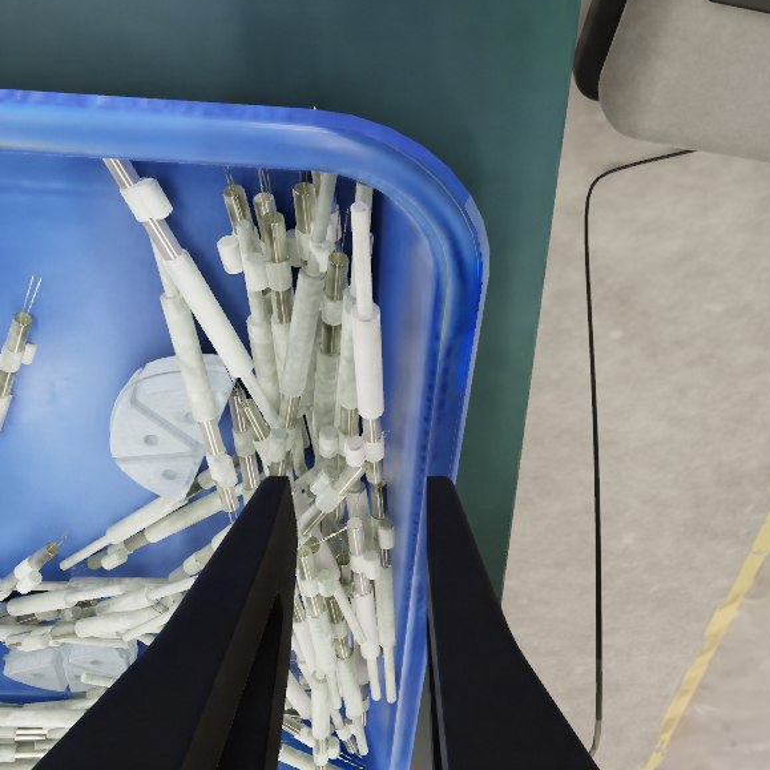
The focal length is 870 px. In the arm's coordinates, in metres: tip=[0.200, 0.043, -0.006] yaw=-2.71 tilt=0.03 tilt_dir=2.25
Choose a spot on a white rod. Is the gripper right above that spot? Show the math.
White rod: pixel (164, 503)
Spot straight below the gripper: (368, 356)
Error right in the image: about -0.051 m
Error up in the image: about -0.069 m
Image right, in the arm's axes = (cos(yaw), sin(yaw)) = (cos(-2.71), sin(-2.71)) = (-0.908, -0.418)
Image up, in the arm's axes = (-sin(yaw), cos(yaw)) = (0.418, -0.908)
Move = error right * image right + error up * image up = -0.051 * (-0.908, -0.418) + (-0.069) * (0.418, -0.908) = (0.017, 0.084) m
New position = tip + move = (0.200, 0.043) + (0.017, 0.084) = (0.217, 0.127) m
Distance to move = sqrt(0.017^2 + 0.084^2) = 0.086 m
Lined up (within 0.02 m)? 0.086 >= 0.02, so no
